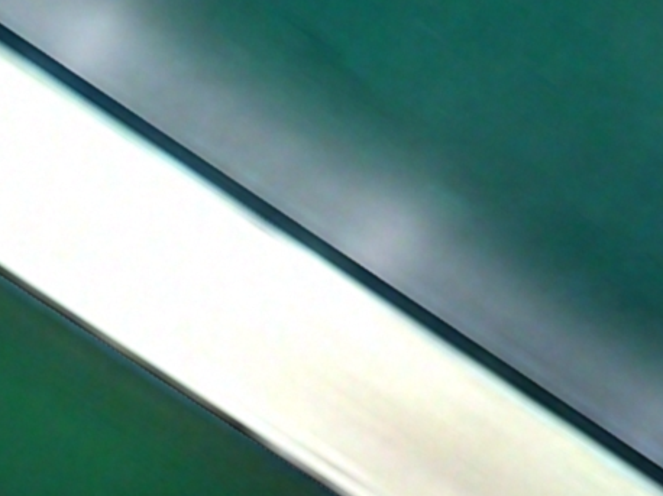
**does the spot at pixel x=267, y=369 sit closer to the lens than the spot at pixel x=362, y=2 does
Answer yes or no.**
No

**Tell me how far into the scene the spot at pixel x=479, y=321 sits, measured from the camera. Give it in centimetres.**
26.5 cm

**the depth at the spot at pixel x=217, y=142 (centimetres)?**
25.7 cm

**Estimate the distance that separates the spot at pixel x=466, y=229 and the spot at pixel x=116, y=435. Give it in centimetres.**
10.1 cm

